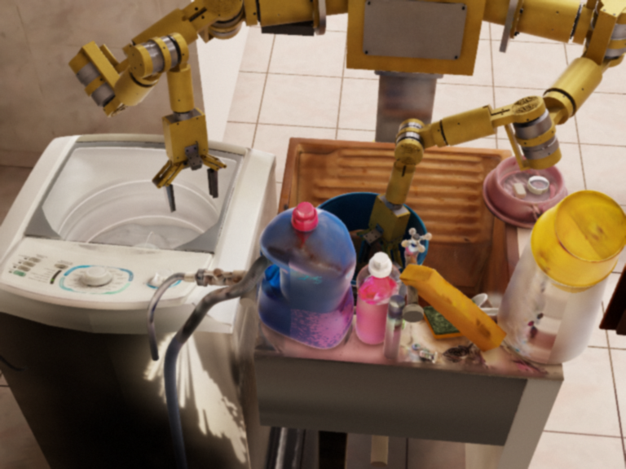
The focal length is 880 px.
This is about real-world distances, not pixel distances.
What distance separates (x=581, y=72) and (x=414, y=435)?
2.930ft

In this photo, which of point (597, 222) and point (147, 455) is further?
point (147, 455)

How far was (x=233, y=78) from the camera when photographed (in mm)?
3792

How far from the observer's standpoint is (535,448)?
78.84 inches

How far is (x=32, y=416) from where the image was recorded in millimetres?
2263

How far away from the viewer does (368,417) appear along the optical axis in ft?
6.459

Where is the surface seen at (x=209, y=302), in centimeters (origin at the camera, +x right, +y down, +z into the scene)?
(-20.1, 13.3, 172.2)

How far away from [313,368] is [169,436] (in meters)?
0.604

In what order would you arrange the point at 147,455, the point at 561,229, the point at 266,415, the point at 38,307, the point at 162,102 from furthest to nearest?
the point at 162,102 > the point at 147,455 > the point at 266,415 > the point at 38,307 > the point at 561,229

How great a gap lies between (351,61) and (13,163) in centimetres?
190.3

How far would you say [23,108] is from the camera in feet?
10.788

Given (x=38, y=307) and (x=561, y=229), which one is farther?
(x=38, y=307)

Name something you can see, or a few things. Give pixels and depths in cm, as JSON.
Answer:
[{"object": "large blue detergent jug", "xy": [306, 283], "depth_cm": 165.5}, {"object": "yellow container", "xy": [594, 245], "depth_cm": 153.4}, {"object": "grey drain hose", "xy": [168, 374], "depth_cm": 194.4}, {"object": "white program dial", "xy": [103, 279], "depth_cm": 183.5}, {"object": "large worn yellow sponge", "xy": [416, 278], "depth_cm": 167.2}, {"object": "water valve", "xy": [204, 282], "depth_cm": 172.9}]

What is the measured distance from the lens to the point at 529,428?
76.36 inches

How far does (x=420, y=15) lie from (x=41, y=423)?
4.587 feet

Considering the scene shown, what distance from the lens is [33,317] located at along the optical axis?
1877mm

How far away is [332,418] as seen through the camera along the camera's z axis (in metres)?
1.987

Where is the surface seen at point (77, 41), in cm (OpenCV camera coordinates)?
(-80.7, -66.4, 302.5)
